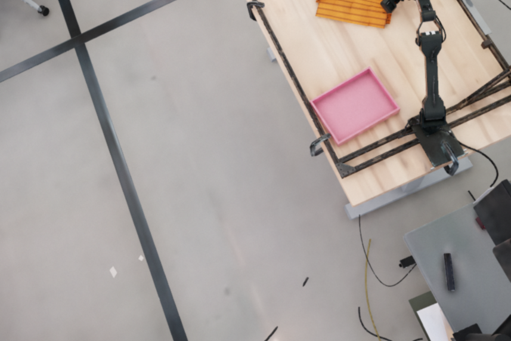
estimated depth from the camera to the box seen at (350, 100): 234 cm
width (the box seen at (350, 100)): 29 cm
